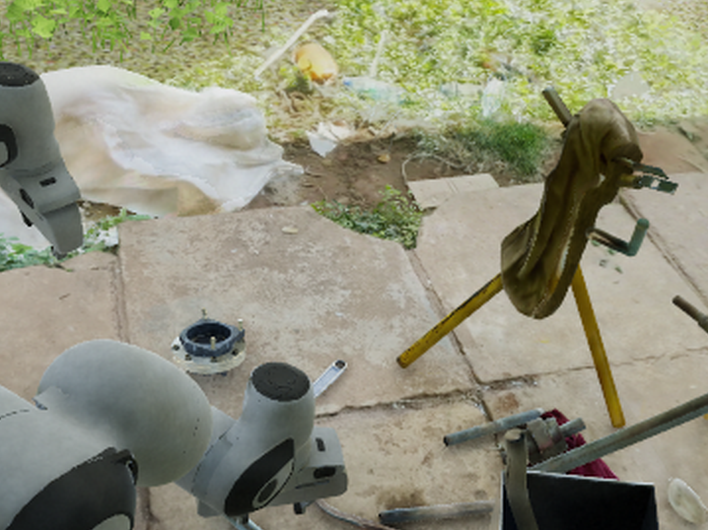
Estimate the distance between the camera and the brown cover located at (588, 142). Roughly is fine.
~4 feet.
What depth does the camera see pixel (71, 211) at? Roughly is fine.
~4 feet.
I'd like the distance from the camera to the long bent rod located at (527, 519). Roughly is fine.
~3 feet.
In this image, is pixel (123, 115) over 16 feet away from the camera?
No.
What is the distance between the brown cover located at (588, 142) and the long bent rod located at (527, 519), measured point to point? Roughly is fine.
~2 feet.
